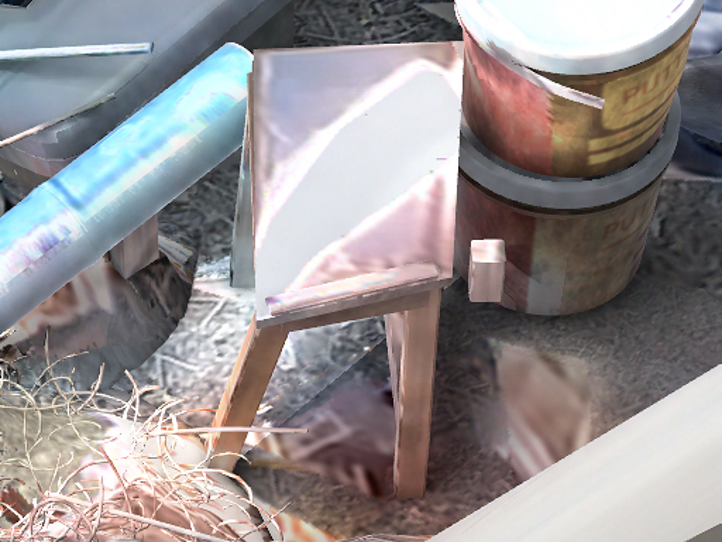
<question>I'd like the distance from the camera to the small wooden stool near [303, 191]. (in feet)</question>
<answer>6.9 ft</answer>
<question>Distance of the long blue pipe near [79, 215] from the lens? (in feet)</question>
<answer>7.3 ft</answer>
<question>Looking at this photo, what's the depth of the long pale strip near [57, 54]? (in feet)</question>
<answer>7.7 ft</answer>
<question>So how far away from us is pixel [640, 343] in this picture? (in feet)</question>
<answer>7.8 ft</answer>
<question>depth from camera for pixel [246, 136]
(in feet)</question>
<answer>7.4 ft</answer>
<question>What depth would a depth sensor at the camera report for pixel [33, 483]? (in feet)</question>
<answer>7.1 ft</answer>
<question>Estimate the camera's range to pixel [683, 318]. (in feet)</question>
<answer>7.8 ft</answer>
